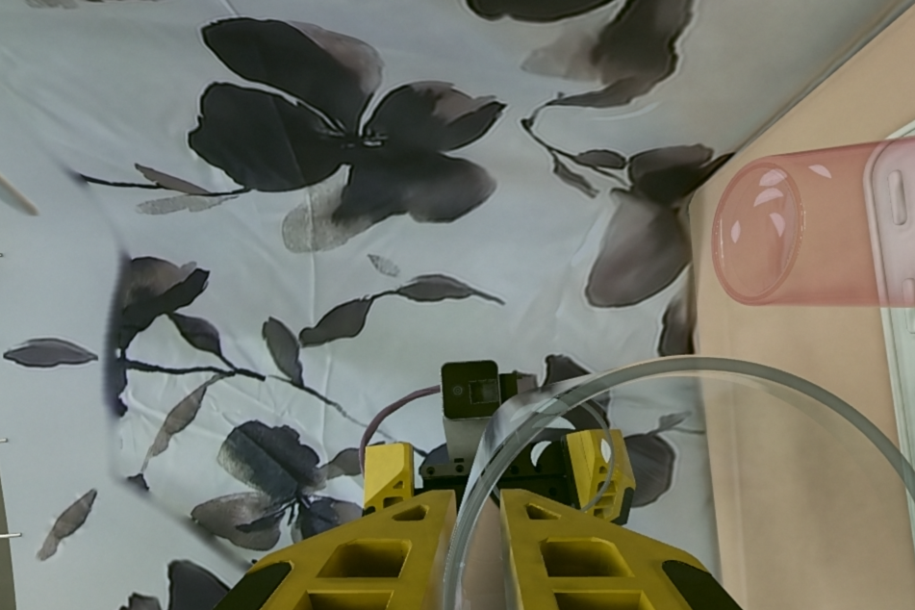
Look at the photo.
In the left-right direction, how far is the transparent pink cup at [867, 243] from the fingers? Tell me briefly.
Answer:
14.9 cm to the right, roughly.
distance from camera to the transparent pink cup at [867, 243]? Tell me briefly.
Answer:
Roughly 18.2 cm.
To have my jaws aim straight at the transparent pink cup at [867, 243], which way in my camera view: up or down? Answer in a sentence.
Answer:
The answer is up.
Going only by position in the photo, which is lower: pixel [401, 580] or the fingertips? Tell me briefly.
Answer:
Pixel [401, 580] is lower in the photo.
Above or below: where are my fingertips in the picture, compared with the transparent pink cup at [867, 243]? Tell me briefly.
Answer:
The fingertips appear below the transparent pink cup at [867, 243] in the picture.
